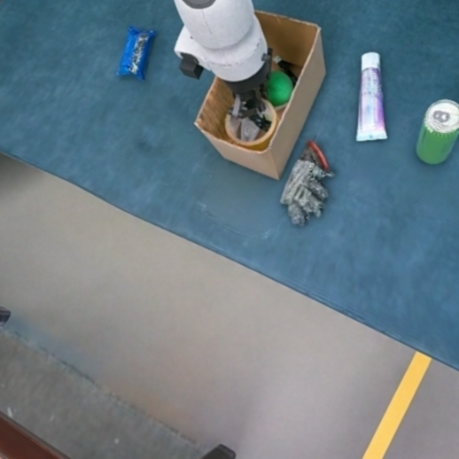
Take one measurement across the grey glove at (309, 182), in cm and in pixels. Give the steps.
True size ~ 13.6 cm
Edges: (293, 224), (321, 154)
Size in the image = sqrt((321 - 293)**2 + (224 - 154)**2) = 75 px
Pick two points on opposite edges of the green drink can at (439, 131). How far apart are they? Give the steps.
True size ~ 6.1 cm
Edges: (421, 123), (456, 139)
Size in the image = sqrt((456 - 421)**2 + (139 - 123)**2) = 38 px
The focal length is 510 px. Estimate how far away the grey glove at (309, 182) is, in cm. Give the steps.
Depth = focal length * true size / size in the image = 510 * 13.6 / 75 = 92.5 cm
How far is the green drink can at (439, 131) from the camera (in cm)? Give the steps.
Depth = focal length * true size / size in the image = 510 * 6.1 / 38 = 81.9 cm
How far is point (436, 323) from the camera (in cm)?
83.1
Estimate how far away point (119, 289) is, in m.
1.759
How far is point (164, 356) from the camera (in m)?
1.668
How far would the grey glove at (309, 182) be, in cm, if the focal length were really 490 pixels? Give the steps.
Depth = focal length * true size / size in the image = 490 * 13.6 / 75 = 88.9 cm
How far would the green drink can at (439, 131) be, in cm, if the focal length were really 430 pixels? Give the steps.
Depth = focal length * true size / size in the image = 430 * 6.1 / 38 = 69.0 cm
